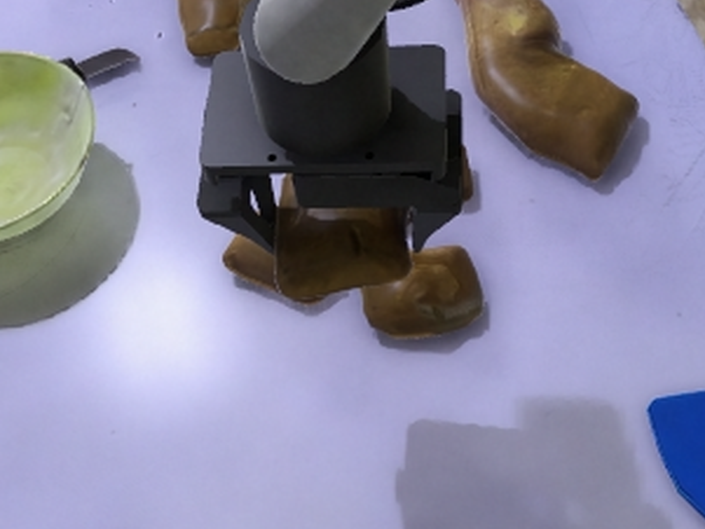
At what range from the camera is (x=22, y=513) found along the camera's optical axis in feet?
1.898

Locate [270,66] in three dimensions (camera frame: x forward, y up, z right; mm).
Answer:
(381, 72, -30)

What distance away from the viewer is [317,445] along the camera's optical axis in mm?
586

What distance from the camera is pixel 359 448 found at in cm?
58.3

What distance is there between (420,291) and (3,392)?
0.882ft

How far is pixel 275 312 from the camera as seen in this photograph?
64.1cm

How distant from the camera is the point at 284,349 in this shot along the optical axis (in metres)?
0.625

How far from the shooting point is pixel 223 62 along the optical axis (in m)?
0.453

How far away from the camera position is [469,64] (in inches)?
28.21

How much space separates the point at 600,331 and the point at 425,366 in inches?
4.28

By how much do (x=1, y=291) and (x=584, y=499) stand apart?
1.308 ft

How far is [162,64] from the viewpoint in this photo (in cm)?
77.5

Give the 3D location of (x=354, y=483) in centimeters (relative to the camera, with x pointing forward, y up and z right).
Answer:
(57.1, -12.6, 0.1)

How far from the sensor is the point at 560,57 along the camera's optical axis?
2.285ft

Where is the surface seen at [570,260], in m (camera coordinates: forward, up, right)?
(0.643, 0.001, 0.138)
